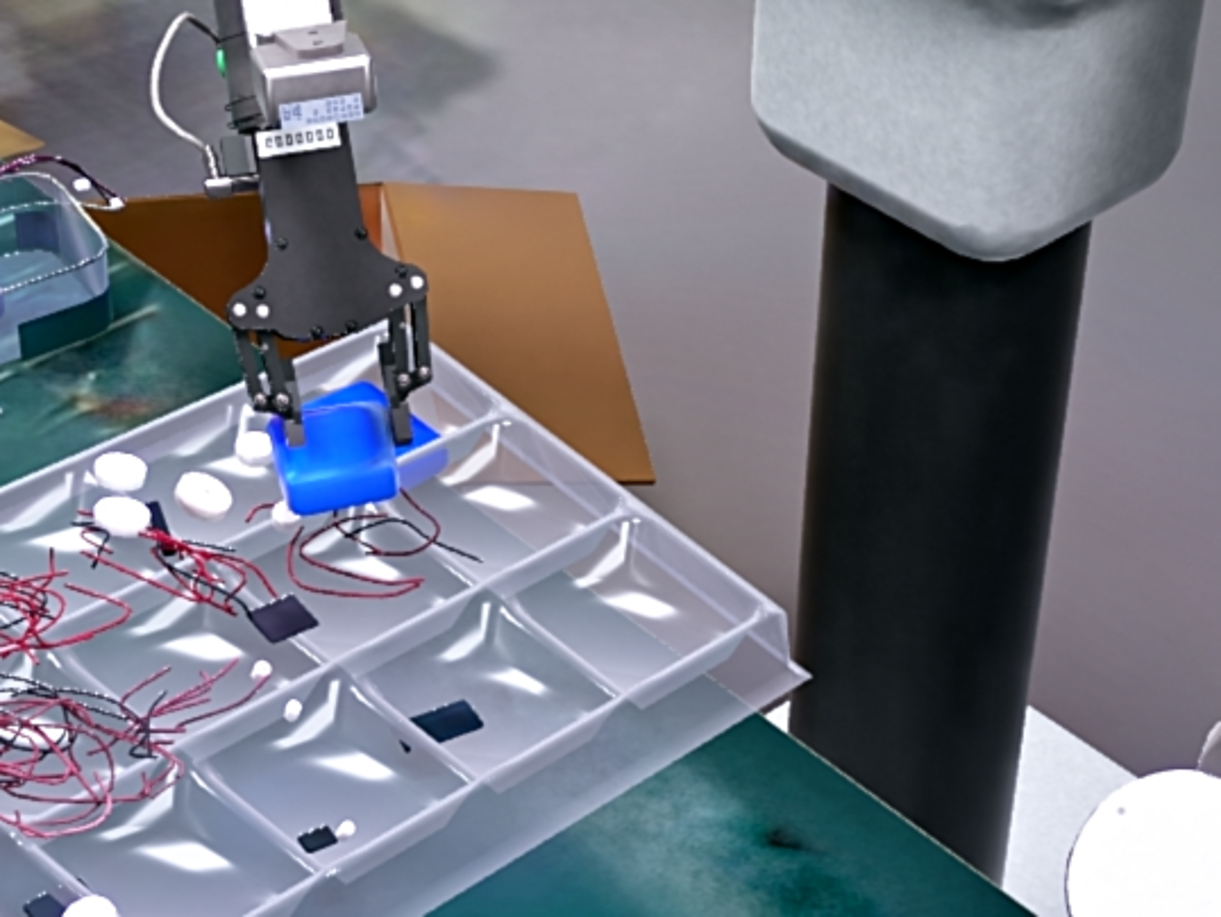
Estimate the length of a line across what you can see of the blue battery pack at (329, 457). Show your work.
Actual size ≈ 5.4 cm
Edges: (274, 469), (394, 445)
Apparent size = sqrt((394 - 274)^2 + (469 - 445)^2) = 122 px
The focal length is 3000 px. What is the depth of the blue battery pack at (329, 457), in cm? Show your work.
Depth = focal length * actual size / apparent size = 3000 * 5.4 / 122 = 132.8 cm
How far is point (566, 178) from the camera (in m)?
3.07
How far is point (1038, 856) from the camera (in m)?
1.91
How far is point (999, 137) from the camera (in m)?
1.33
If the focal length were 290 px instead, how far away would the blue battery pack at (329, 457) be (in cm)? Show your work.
Depth = focal length * actual size / apparent size = 290 * 5.4 / 122 = 12.8 cm
